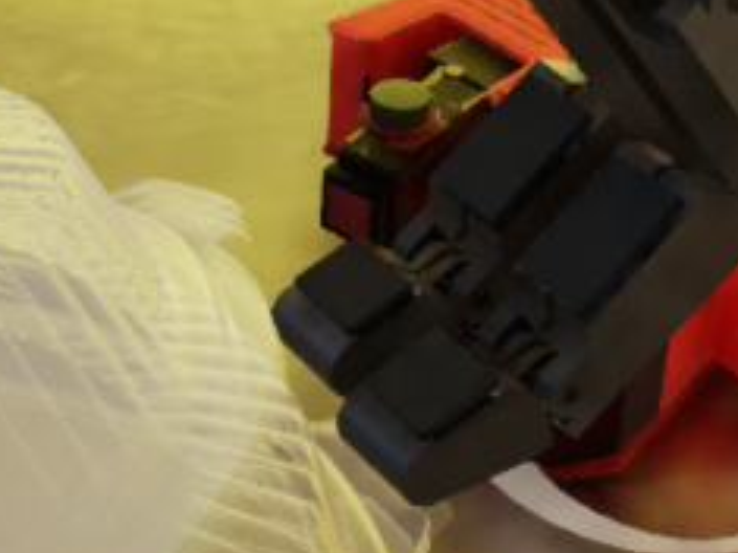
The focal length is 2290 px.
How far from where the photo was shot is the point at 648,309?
0.42m

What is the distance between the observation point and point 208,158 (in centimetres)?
61.3

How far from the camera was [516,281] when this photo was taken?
435 millimetres

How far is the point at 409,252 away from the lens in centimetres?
45.4

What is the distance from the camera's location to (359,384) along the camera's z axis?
43.7 cm

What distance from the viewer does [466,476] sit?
1.375 feet

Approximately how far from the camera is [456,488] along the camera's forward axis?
419 millimetres

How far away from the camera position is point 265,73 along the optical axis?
0.65 meters
